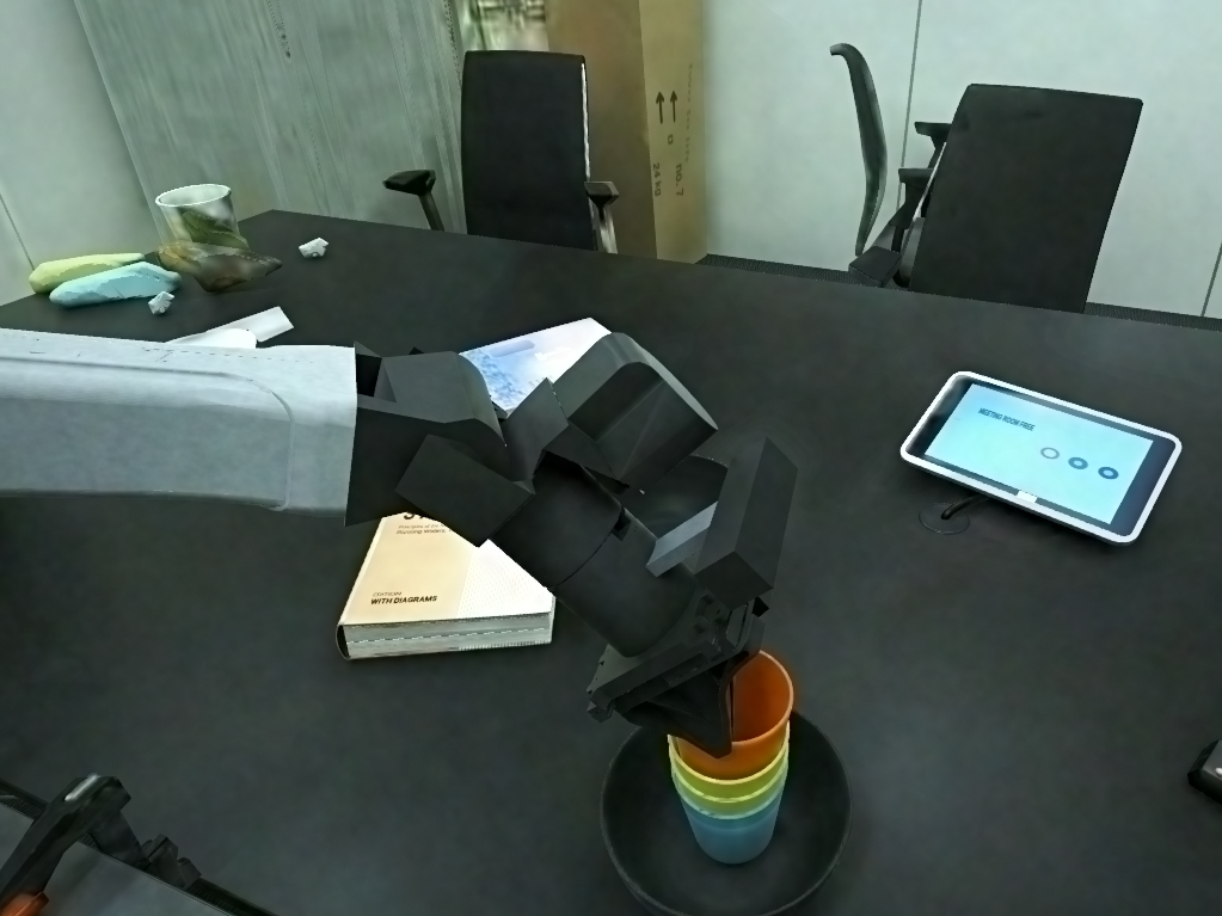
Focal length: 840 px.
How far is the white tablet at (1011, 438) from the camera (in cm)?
90.8
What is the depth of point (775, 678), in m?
0.545
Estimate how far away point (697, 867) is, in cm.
58.8
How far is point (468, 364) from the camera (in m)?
0.401
